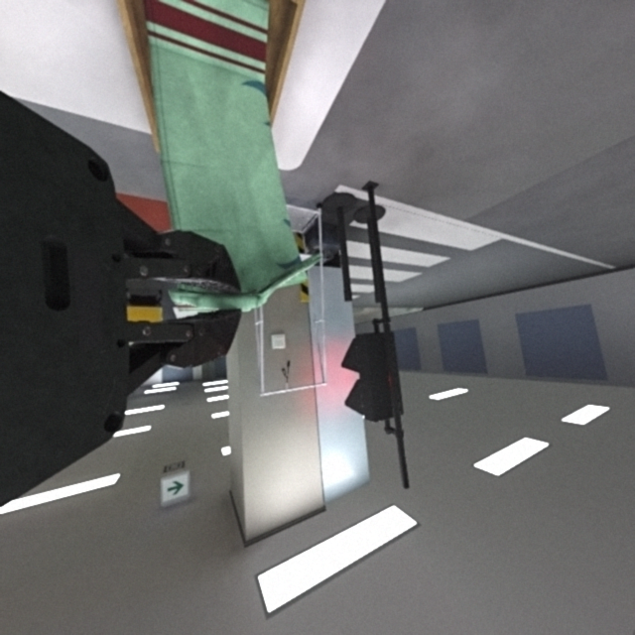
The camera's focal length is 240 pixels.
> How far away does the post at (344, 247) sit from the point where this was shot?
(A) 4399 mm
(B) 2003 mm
(B) 2003 mm
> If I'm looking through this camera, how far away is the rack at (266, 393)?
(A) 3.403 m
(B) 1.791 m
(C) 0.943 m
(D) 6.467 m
(B) 1.791 m
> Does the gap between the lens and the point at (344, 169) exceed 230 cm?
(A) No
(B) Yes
(A) No
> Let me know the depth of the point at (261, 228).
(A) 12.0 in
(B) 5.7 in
(A) 12.0 in
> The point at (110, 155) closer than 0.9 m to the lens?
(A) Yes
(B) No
(B) No
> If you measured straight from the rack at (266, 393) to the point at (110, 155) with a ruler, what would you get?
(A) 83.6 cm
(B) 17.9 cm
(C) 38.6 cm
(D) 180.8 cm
(D) 180.8 cm
